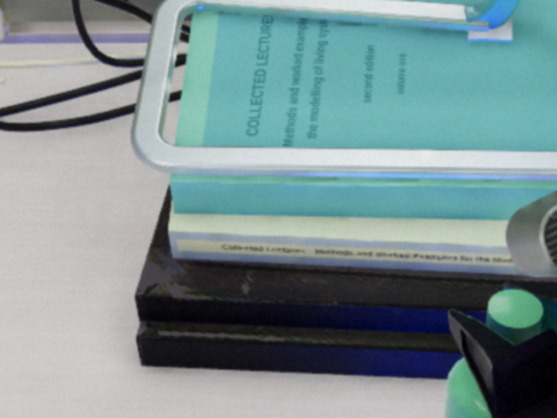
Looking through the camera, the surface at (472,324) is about 63 cm away.
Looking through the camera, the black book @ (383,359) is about 86 cm away.
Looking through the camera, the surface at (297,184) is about 84 cm away.
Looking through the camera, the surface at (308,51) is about 91 cm away.
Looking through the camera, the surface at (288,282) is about 86 cm away.
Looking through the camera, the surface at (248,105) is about 88 cm away.
